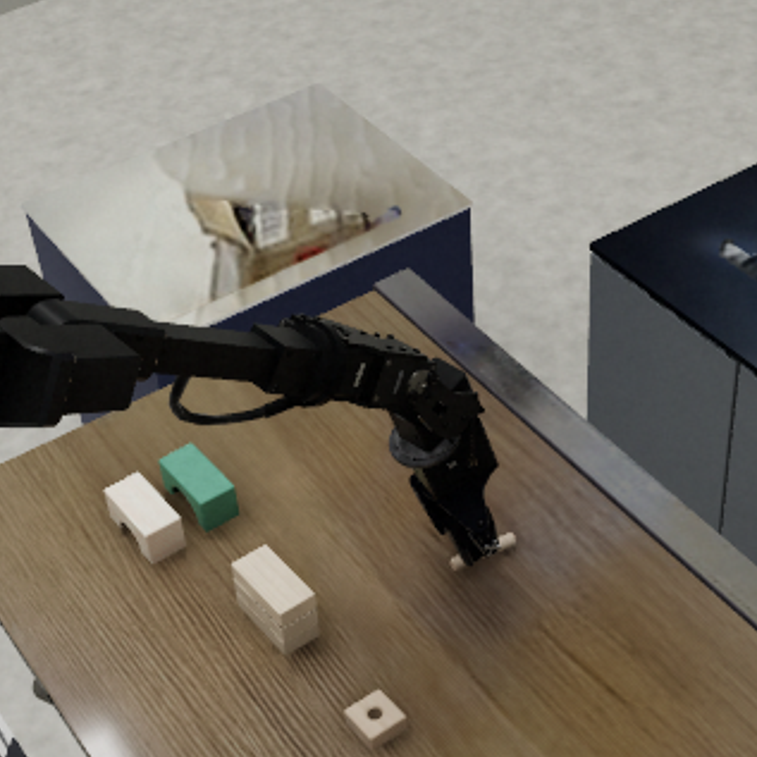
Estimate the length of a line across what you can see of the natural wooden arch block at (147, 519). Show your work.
Real size ~ 6.6 cm
Edges: (115, 482), (175, 551)
Size in pixels = sqrt((175 - 115)**2 + (551 - 482)**2) = 91 px
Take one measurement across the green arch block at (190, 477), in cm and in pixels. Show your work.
Real size ~ 6.6 cm
Edges: (168, 453), (230, 520)
Size in pixels = sqrt((230 - 168)**2 + (520 - 453)**2) = 91 px
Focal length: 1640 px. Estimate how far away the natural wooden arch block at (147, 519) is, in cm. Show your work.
Distance = focal length * real size / size in pixels = 1640 * 6.6 / 91 = 118.9 cm
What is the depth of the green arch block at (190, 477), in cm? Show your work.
Distance = focal length * real size / size in pixels = 1640 * 6.6 / 91 = 118.9 cm
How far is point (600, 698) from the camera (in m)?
1.022
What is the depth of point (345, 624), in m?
1.081
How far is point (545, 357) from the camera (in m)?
2.406
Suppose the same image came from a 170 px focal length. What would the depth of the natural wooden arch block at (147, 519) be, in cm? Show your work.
Distance = focal length * real size / size in pixels = 170 * 6.6 / 91 = 12.3 cm
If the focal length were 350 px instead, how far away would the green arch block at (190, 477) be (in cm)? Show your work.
Distance = focal length * real size / size in pixels = 350 * 6.6 / 91 = 25.4 cm
